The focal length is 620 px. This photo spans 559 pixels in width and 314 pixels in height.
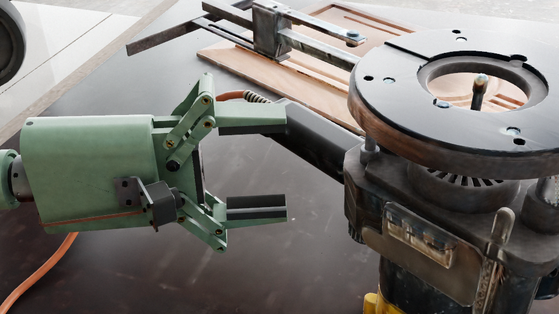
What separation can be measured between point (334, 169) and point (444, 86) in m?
0.395

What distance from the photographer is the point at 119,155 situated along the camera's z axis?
44.9 centimetres

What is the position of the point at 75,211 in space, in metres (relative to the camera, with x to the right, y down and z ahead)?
(-0.158, 0.042, 0.476)

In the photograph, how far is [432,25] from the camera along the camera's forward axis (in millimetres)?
1018

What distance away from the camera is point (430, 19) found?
3.410 feet

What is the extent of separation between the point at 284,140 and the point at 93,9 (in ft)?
5.013

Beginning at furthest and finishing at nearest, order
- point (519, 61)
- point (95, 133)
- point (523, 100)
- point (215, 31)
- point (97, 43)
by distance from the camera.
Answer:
point (97, 43) → point (523, 100) → point (215, 31) → point (95, 133) → point (519, 61)

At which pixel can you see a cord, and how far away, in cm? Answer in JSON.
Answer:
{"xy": [21, 288], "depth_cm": 55.4}

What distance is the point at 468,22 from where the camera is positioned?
3.370 feet

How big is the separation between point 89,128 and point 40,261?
0.688ft

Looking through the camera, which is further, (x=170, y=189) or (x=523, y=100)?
(x=523, y=100)

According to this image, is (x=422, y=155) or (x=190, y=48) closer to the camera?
(x=422, y=155)

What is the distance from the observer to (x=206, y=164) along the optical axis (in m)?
0.715

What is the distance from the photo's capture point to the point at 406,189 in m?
0.415

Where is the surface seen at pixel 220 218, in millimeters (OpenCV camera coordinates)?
(-48, 51, 508)

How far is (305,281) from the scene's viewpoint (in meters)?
0.565

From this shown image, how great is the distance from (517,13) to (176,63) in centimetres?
125.3

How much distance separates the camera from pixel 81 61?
3.271ft
